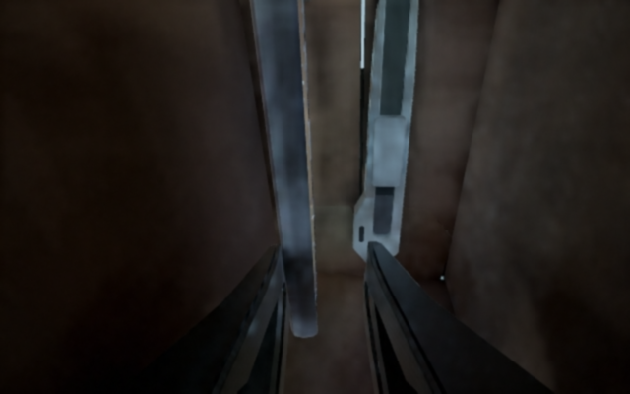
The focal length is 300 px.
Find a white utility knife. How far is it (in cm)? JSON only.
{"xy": [387, 181], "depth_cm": 14.5}
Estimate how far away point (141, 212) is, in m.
0.073
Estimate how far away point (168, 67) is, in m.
0.083
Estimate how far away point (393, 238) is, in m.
0.165
